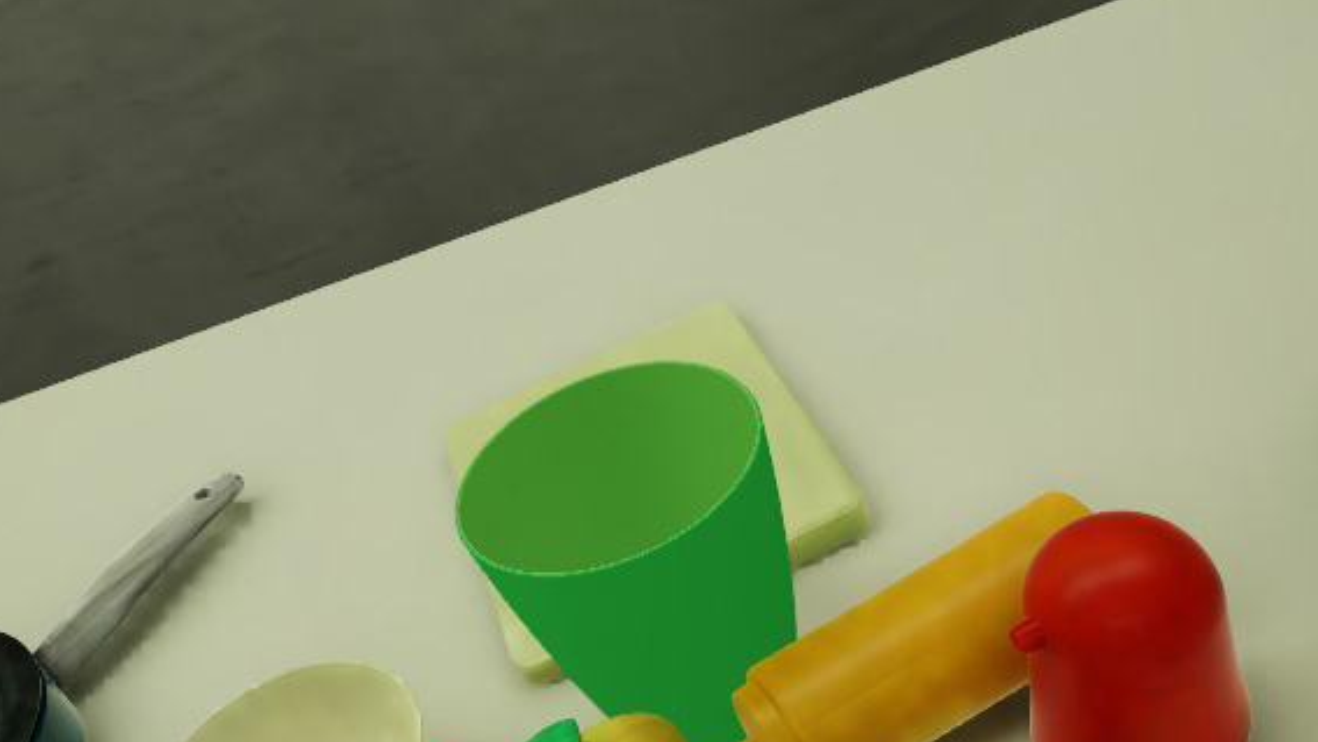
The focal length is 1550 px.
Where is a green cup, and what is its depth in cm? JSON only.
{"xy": [679, 584], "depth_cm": 34.3}
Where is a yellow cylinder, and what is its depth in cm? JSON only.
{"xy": [870, 678], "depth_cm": 34.9}
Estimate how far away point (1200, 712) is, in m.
0.315
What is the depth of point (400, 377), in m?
0.597
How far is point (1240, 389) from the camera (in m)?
0.422
